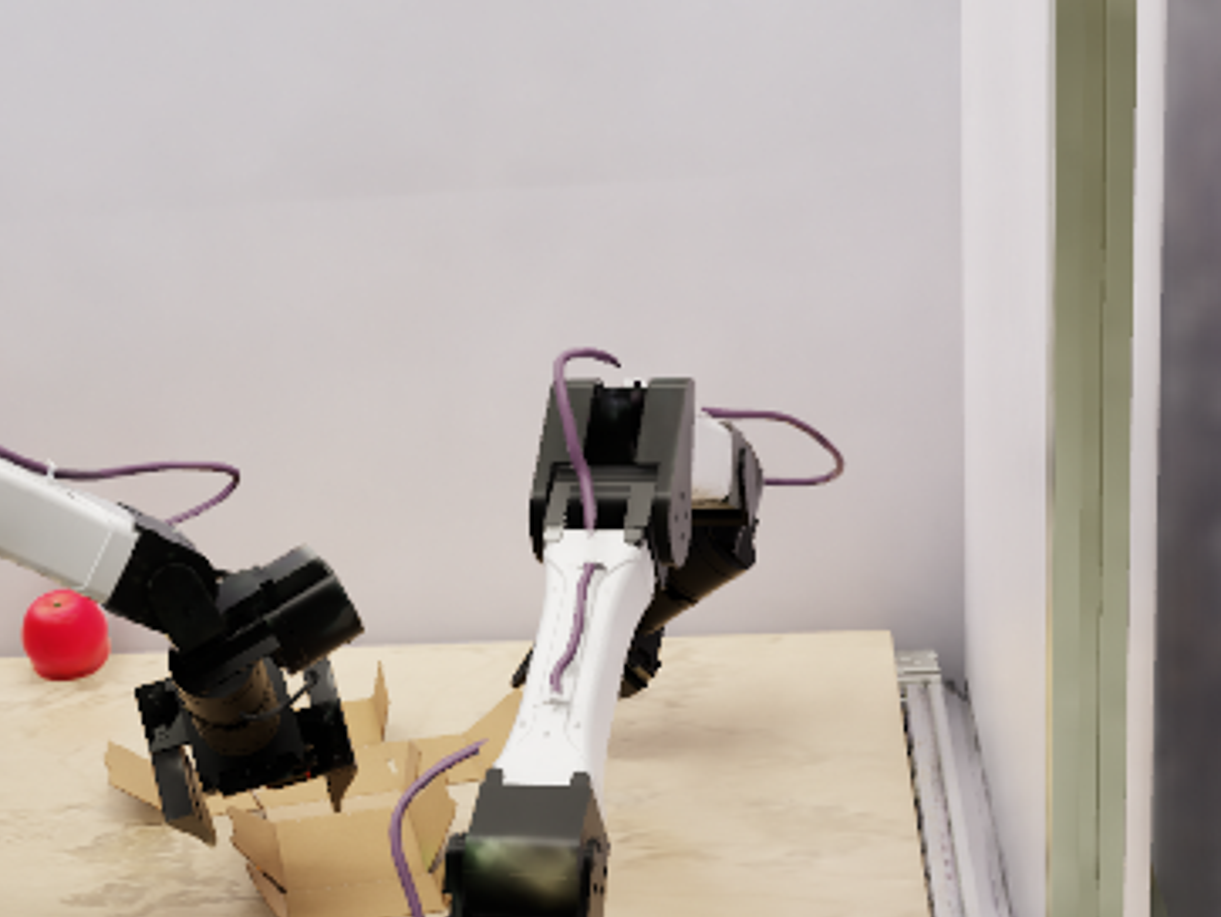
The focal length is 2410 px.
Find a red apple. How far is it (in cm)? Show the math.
Location: (72, 652)
Endpoints: (21, 635), (107, 635)
Size in pixels = 107 − 21 = 86 px
Real size ≈ 7.6 cm
Distance from the camera = focal length × real size / size in pixels = 2410 × 7.6 / 86 = 213.0 cm
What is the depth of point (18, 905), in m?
1.707
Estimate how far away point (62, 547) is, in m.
1.467
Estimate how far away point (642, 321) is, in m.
2.043
